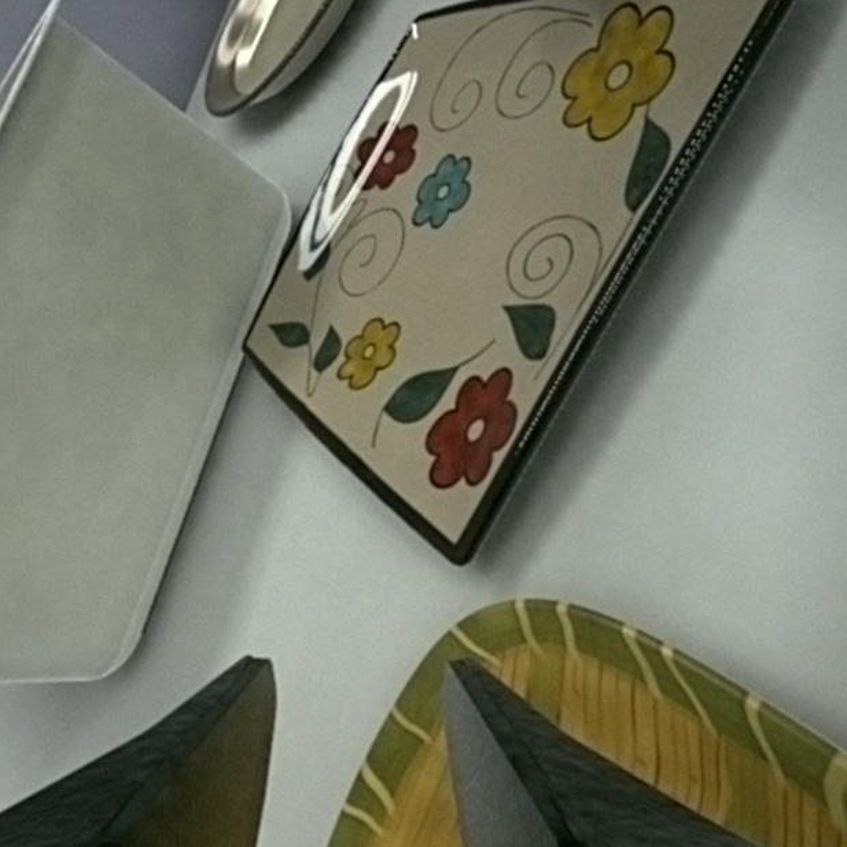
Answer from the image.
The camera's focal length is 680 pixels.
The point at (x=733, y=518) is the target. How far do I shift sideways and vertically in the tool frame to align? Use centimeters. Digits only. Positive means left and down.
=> (-9.7, 2.5)
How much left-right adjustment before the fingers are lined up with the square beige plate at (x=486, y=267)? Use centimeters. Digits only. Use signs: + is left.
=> -5.2
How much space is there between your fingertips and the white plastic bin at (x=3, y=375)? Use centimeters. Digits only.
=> 25.9
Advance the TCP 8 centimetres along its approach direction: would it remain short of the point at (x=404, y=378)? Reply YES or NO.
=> YES
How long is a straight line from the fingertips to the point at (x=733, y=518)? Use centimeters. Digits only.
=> 11.4
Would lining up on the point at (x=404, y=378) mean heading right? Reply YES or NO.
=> YES
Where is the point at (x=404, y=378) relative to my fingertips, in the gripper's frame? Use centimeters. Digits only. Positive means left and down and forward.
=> (-2.0, 5.2, 16.1)
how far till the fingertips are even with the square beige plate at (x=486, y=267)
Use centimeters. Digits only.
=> 17.3
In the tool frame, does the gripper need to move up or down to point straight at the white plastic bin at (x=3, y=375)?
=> down
